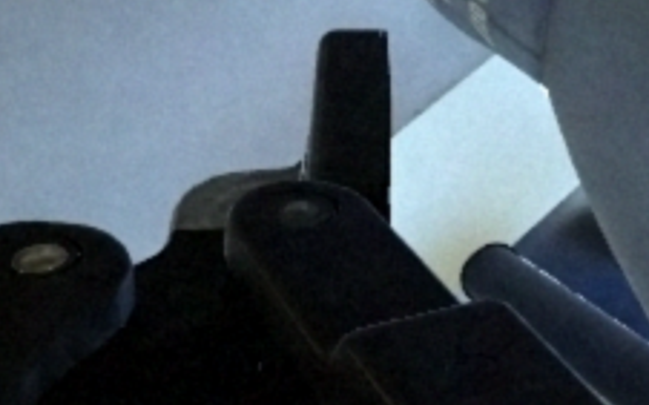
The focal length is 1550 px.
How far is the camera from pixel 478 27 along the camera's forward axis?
238 mm

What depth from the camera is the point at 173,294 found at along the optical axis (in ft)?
0.40

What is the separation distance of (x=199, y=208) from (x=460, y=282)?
392 mm

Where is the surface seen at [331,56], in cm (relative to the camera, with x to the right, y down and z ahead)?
(0.1, -1.4, 15.1)

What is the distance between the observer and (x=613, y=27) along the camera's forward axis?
0.635ft

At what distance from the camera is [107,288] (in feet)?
0.37

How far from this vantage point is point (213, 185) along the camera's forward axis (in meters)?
0.14

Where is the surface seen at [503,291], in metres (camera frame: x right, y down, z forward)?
(0.057, 0.028, 0.488)

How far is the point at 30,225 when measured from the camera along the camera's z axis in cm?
11.9

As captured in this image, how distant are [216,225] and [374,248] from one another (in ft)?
0.07

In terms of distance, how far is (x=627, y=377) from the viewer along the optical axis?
1.330 feet

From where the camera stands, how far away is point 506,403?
0.09m

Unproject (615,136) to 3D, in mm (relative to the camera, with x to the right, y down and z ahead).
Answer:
(38, -9, 201)

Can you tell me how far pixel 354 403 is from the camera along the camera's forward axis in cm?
9.7

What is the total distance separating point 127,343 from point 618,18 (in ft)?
0.32
